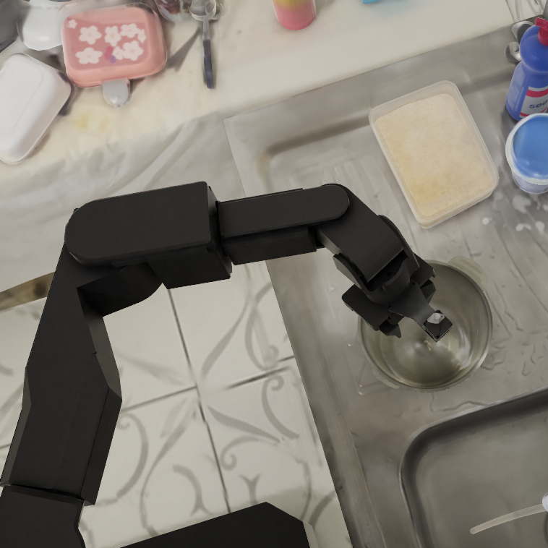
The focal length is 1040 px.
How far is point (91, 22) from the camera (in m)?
1.871
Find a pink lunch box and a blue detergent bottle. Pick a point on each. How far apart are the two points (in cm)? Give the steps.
Pink lunch box: pixel (130, 34), depth ≈ 186.2 cm
Blue detergent bottle: pixel (525, 100), depth ≈ 157.3 cm
Gap across the image ≈ 68.9 cm
Depth gap = 186.2 − 157.3 = 28.9 cm
Straight-line distance = √(gap across the image² + depth gap²) = √(68.9² + 28.9²) = 74.7 cm
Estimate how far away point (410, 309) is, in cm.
121.2
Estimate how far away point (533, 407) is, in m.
1.598
